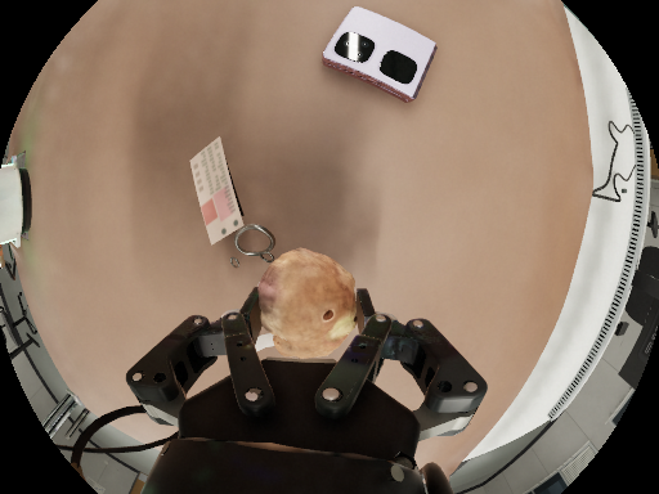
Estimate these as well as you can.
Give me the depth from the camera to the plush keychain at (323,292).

5.1 in

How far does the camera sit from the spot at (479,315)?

9.2 in

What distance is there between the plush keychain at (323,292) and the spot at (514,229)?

9.1 in

